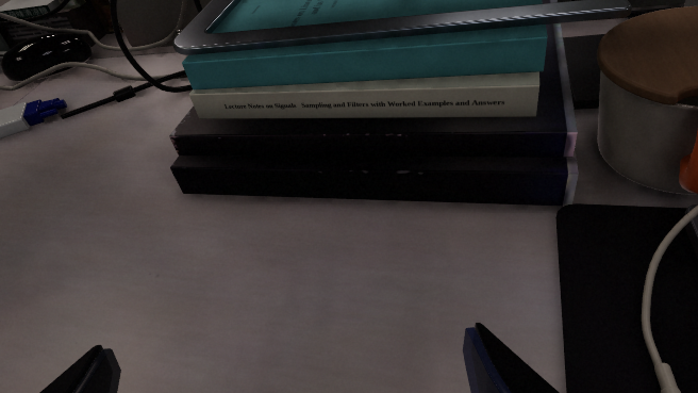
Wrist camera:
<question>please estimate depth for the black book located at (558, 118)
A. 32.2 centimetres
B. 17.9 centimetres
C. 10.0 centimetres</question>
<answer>A</answer>
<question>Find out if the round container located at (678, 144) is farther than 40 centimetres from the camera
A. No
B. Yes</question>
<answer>A</answer>
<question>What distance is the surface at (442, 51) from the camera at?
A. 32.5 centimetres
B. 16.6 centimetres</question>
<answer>A</answer>
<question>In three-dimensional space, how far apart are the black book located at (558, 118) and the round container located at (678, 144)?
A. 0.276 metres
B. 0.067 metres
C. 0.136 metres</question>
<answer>B</answer>
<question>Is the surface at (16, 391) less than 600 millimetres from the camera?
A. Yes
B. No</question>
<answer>A</answer>
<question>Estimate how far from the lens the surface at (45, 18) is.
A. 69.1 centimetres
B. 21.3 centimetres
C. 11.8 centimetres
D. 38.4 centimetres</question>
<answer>A</answer>
